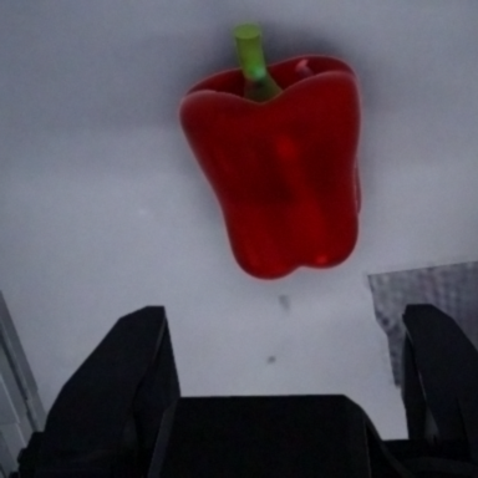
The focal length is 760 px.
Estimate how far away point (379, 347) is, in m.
0.277
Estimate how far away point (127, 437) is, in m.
0.137
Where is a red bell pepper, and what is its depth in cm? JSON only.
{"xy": [298, 157], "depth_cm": 19.9}
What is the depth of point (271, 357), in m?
0.278
